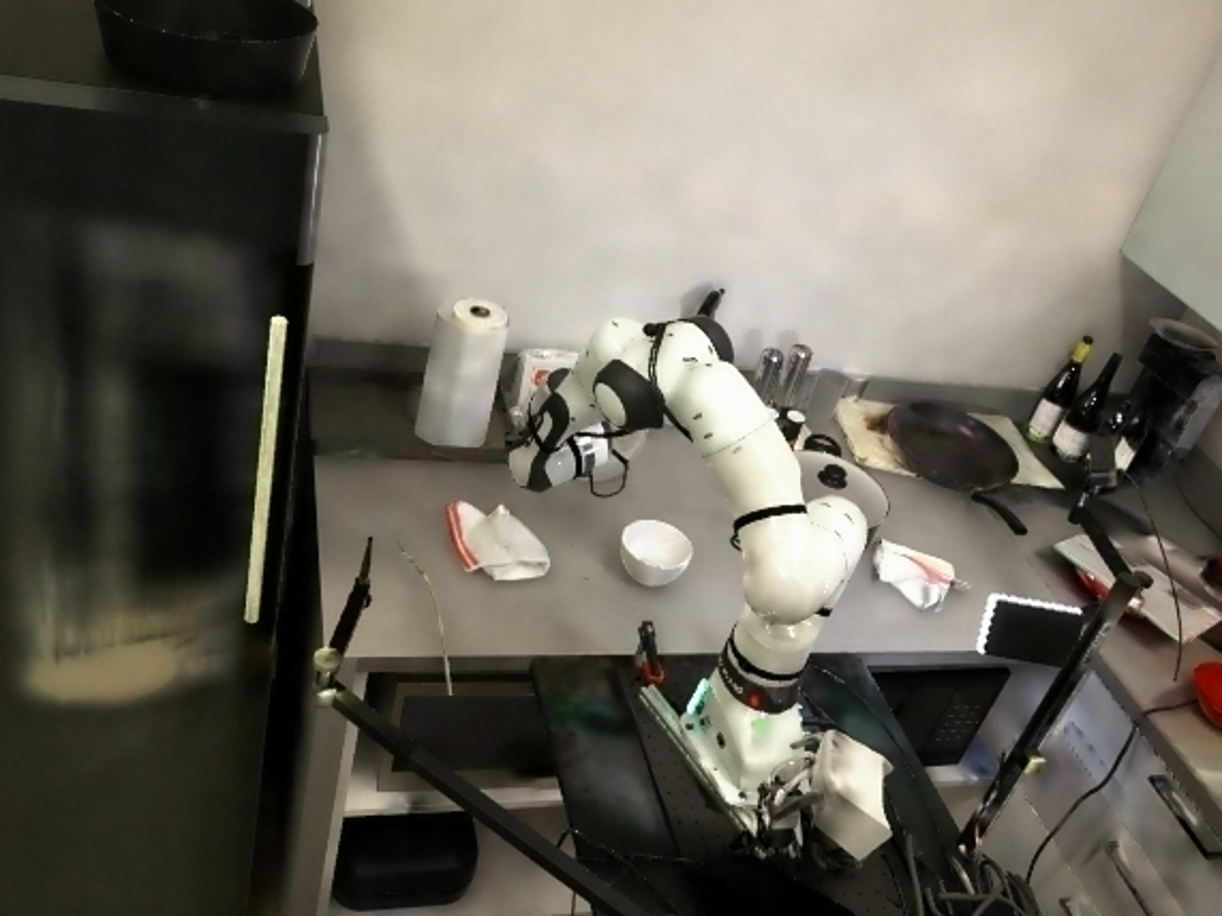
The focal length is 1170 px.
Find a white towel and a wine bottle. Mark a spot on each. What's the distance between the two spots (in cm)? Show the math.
White towel: at (495, 544), depth ≈ 207.7 cm
Wine bottle: at (1043, 416), depth ≈ 286.7 cm
Offset across the image ≈ 130.4 cm
Depth offset = 286.7 − 207.7 = 79.0 cm
Straight-line distance = √(offset across the image² + depth offset²) = √(130.4² + 79.0²) = 152.5 cm
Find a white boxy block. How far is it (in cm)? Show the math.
Pixel: (833, 807)
Edges: (782, 762), (887, 822)
Size in pixels = √((887 − 782)² + (822 − 762)²) = 121 px
Actual size ≈ 15.1 cm
Distance = focal length × actual size / size in pixels = 1170 × 15.1 / 121 = 146.0 cm
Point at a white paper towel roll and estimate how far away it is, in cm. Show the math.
Pixel: (444, 407)
Edges: (447, 444), (477, 298)
Size in pixels = √((477 − 447)² + (444 − 298)²) = 149 px
Actual size ≈ 29.4 cm
Distance = focal length × actual size / size in pixels = 1170 × 29.4 / 149 = 230.9 cm
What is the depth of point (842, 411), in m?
2.77
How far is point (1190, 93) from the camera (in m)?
2.54
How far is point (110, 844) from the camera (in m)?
2.01
